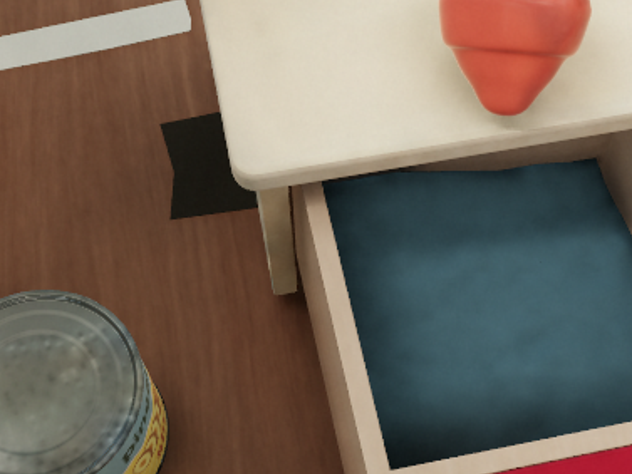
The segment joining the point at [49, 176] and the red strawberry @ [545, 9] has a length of 8.5 inches.
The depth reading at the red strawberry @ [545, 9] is 10.2 inches.
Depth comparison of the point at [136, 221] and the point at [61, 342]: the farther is the point at [136, 221].
